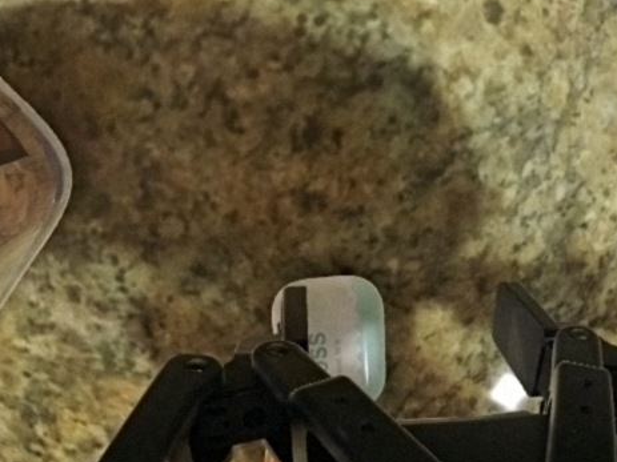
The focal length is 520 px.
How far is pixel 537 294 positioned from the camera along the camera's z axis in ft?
0.713

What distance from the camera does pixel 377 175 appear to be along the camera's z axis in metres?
0.200

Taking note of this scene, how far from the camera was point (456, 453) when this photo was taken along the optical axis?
8.3cm

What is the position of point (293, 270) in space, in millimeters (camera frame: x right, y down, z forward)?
(-6, 16, 210)

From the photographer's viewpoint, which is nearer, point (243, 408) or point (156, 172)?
point (243, 408)

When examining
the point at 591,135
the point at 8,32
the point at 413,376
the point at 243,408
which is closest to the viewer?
the point at 243,408

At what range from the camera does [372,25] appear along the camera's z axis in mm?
185

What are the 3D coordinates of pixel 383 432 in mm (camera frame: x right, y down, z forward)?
(13, 33, 81)

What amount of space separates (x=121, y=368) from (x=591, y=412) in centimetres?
19.8

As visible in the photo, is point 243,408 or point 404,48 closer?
point 243,408

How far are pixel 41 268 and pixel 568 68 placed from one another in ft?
0.786

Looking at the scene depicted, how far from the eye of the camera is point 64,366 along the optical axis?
0.219 m

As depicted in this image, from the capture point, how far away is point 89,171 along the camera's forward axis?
0.640 feet

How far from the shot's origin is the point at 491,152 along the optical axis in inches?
7.84

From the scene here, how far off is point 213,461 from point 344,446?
0.152 feet

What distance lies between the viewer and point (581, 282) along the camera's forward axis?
217 millimetres

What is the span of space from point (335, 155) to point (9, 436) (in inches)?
8.71

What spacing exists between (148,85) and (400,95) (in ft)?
0.315

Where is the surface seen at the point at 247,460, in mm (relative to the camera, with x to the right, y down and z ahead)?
(-31, 113, 236)

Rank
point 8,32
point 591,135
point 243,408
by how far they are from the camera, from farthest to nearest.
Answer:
point 591,135
point 8,32
point 243,408

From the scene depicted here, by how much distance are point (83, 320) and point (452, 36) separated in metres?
0.195

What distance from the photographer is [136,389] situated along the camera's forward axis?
22.3cm
